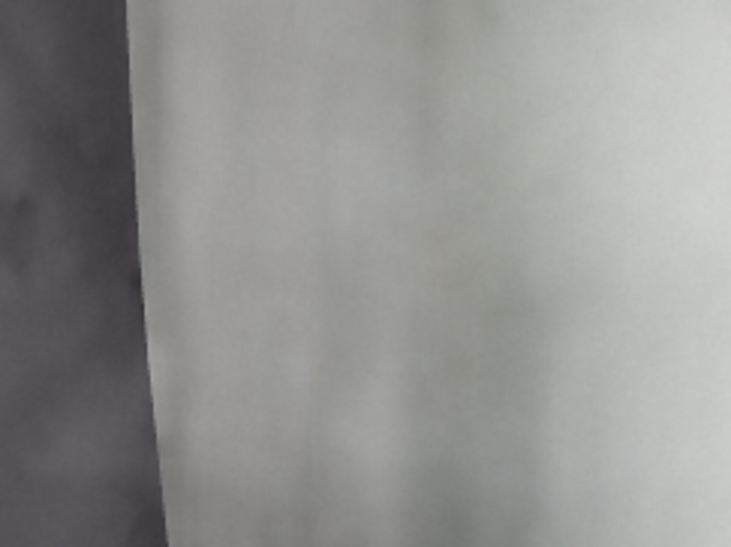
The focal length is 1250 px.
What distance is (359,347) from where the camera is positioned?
0.11 meters

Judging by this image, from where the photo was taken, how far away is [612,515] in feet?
0.40

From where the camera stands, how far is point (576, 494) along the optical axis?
0.12 meters

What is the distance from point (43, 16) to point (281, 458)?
0.221 ft

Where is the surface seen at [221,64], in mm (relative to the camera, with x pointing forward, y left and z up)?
(115, 13, 18)

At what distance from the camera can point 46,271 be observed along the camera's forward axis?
16.0cm

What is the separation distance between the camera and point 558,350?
0.376 ft

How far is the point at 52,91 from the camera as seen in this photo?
0.16 m

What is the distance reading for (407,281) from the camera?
11.2 cm

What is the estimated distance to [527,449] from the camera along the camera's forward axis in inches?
4.57

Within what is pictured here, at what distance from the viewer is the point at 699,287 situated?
0.12m

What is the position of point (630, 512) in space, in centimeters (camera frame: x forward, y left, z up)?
(12.1, -2.6, -2.4)

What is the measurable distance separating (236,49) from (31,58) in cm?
5.1

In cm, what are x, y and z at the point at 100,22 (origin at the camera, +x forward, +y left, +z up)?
(16.6, 3.3, 3.2)
